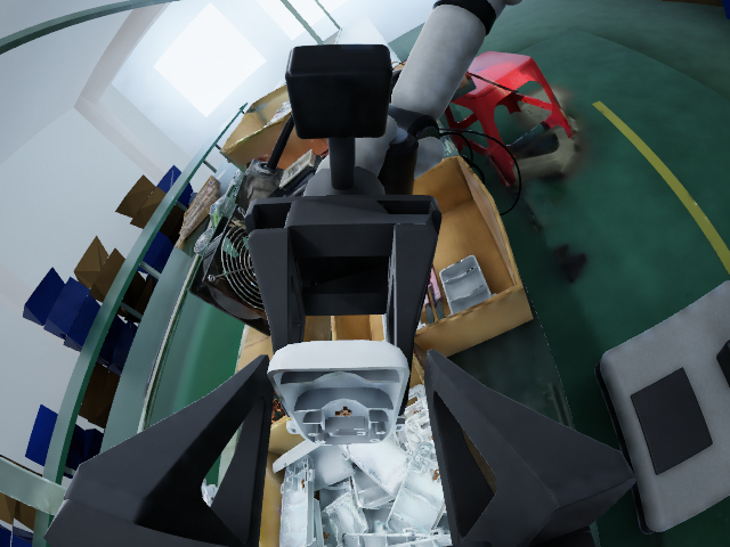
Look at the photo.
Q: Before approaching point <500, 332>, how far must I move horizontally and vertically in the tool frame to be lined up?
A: right 13.4 centimetres / down 9.4 centimetres
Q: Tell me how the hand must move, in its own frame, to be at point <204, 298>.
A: left 16.5 centimetres / down 10.0 centimetres / forward 21.9 centimetres
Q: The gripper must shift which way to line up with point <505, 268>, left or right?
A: right
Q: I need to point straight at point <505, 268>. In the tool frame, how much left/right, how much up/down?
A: right 15.8 centimetres / down 5.8 centimetres
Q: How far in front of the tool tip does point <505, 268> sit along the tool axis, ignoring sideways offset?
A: 19.3 centimetres
